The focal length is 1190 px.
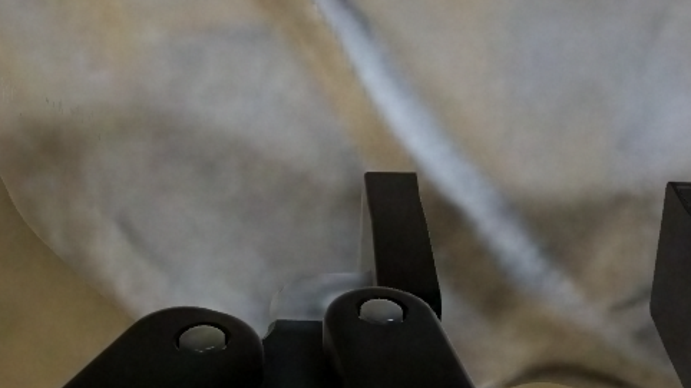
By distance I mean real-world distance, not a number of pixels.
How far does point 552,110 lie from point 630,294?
0.041m

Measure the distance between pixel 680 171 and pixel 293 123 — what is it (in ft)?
0.203

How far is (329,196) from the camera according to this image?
19.7cm

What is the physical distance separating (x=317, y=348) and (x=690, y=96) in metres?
0.084

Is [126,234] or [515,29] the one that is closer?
[515,29]

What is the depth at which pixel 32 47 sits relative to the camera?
0.685ft

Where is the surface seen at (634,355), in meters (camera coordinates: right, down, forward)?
(0.051, 0.028, 0.211)

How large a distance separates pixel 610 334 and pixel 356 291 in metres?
0.094

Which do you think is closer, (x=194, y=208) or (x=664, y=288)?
(x=664, y=288)

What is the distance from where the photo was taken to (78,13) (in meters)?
0.200

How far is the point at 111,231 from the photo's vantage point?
0.204 metres

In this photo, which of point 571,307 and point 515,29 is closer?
point 515,29

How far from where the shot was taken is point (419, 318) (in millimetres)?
122

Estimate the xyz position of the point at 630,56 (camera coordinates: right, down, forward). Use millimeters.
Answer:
(42, -20, 177)

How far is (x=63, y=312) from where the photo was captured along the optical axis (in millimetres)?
274

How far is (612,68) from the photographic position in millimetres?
178

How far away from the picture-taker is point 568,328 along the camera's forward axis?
205 mm

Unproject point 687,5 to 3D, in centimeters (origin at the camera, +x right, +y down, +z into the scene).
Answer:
(4.9, -2.7, 17.4)

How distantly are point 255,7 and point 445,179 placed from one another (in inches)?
1.61

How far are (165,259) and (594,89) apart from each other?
7.6 centimetres

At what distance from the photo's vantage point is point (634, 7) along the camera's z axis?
173mm
